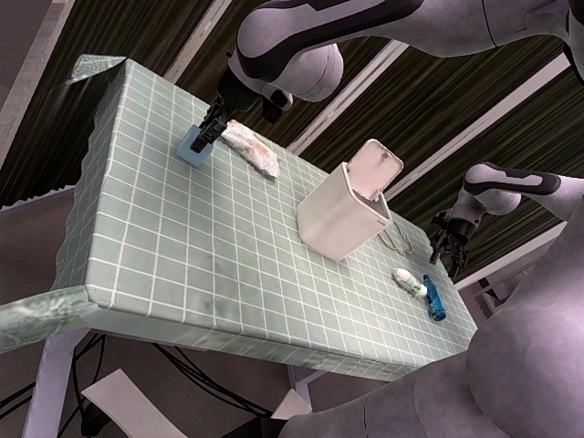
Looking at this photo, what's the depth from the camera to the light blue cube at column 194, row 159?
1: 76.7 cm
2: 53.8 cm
1
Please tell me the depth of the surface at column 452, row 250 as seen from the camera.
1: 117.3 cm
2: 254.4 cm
1
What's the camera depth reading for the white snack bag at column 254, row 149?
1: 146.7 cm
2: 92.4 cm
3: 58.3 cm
2
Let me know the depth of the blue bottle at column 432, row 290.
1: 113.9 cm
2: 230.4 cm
1
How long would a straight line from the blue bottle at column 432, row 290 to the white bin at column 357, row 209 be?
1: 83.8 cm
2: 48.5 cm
2
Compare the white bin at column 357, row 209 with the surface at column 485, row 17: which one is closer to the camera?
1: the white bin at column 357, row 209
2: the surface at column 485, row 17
2
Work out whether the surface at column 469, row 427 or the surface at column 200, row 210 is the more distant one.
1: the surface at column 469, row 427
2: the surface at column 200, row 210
2
